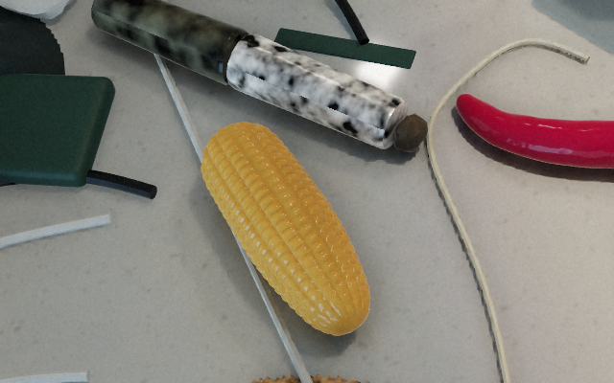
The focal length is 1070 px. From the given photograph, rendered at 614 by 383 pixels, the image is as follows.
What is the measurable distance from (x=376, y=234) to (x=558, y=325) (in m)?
0.09

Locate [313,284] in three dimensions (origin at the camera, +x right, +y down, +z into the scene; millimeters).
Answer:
(3, 38, 439)

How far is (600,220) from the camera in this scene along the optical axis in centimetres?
47.9

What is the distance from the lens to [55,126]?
53.2cm

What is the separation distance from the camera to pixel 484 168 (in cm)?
50.2

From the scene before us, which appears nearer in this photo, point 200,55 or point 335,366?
point 335,366

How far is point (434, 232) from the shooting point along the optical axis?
0.49m

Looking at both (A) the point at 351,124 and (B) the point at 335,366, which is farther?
(A) the point at 351,124

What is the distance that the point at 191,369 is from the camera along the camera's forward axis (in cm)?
46.5

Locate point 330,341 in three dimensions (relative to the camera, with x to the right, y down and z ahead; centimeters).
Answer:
(1.0, 6.5, 46.4)

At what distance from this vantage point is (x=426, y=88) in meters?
0.53

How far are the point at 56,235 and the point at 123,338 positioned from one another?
0.07 meters

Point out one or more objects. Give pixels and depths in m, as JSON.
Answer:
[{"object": "thin curved strip", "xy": [568, 50], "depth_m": 0.530}, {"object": "yellow corn", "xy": [274, 243], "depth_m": 0.449}, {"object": "red chili pepper", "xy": [502, 128], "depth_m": 0.492}]

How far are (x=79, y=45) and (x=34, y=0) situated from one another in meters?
0.04

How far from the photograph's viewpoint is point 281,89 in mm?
515

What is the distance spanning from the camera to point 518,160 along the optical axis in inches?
19.78

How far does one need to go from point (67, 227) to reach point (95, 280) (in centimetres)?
3.2

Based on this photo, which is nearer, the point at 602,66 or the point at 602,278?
the point at 602,278
